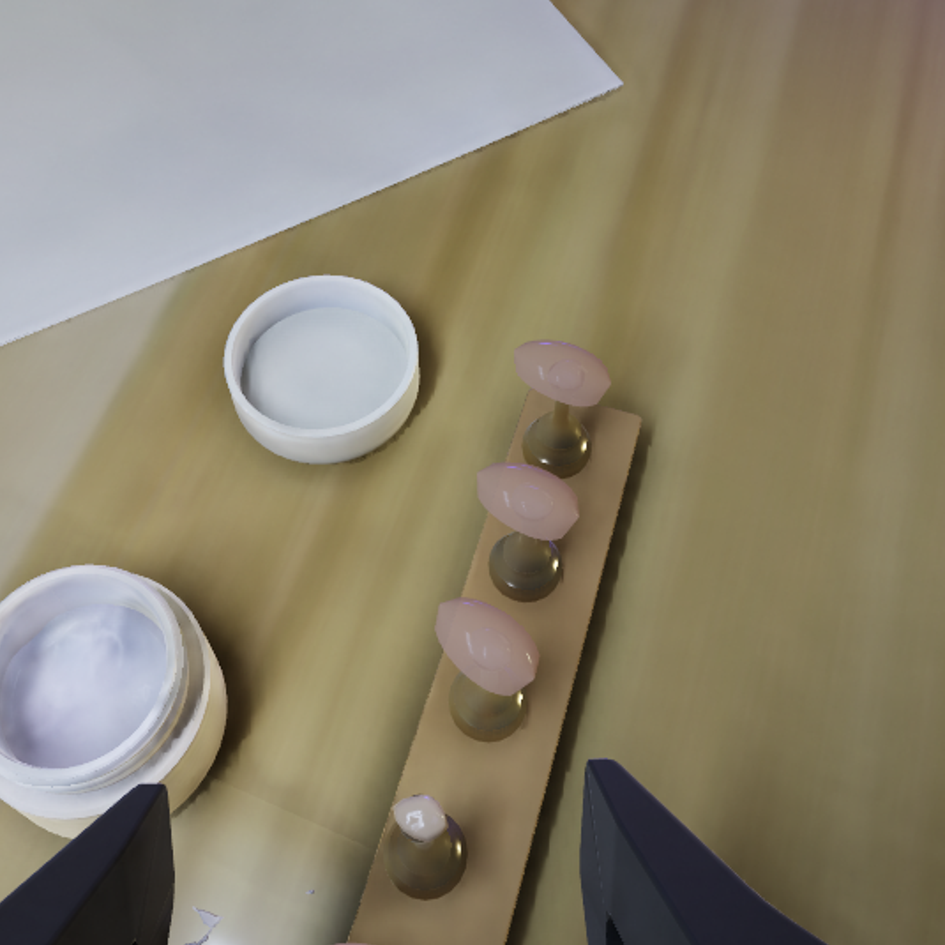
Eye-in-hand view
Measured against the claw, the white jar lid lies left.
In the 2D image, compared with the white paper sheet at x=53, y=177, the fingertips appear lower.
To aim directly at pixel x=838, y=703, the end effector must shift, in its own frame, down.
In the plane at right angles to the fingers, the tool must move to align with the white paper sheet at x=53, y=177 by 2.7 inches left and 1.6 inches up.
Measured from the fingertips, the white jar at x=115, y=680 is 2.4 inches away.
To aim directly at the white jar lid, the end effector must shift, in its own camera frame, up.
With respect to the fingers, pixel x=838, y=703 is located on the right.
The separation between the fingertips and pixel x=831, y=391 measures 4.8 inches.
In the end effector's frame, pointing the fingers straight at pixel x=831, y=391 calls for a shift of 3.0 inches right and 0.4 inches up.
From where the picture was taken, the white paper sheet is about 9.1 inches away.
